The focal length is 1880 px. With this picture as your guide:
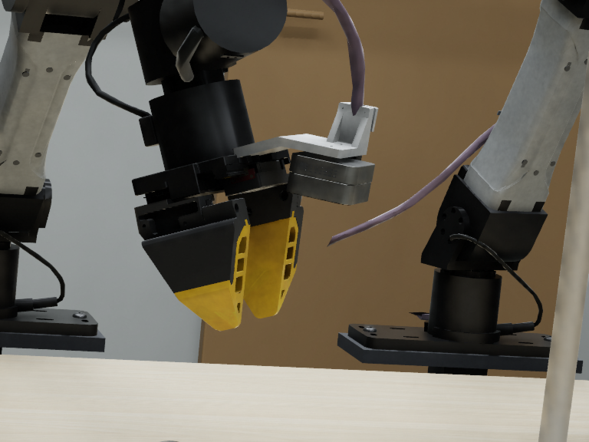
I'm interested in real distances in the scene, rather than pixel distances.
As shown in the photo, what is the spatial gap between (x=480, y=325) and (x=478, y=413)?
233 millimetres

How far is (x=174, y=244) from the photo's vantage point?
1.088 meters

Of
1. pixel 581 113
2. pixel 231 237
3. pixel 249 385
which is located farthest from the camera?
pixel 249 385

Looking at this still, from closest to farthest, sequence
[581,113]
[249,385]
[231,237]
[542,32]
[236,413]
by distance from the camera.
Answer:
[231,237]
[581,113]
[236,413]
[249,385]
[542,32]

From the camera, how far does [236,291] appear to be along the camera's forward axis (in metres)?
1.102

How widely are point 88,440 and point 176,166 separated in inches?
9.24

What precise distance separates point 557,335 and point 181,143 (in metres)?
0.303

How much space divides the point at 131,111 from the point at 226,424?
0.291m

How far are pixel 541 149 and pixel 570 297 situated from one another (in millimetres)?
398

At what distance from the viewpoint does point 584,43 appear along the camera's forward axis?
5.163 ft

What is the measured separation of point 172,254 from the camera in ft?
3.575

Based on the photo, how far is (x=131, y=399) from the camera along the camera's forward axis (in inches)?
54.97

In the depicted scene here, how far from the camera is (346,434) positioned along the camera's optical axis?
1.349 metres

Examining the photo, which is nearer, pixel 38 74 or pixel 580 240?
pixel 580 240

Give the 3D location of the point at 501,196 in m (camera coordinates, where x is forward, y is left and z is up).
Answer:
(1.639, -0.180, 0.022)

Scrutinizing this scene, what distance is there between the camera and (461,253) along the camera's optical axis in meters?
1.671

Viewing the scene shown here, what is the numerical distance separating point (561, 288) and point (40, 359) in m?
0.466

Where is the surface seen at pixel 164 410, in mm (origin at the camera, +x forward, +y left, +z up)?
(1369, 95, -138)

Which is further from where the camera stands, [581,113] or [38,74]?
[38,74]

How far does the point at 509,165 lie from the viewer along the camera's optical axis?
5.353ft

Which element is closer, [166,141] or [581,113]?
[166,141]

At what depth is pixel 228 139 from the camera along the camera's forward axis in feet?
3.664

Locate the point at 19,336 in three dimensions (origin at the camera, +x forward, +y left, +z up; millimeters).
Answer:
(1576, 230, -97)
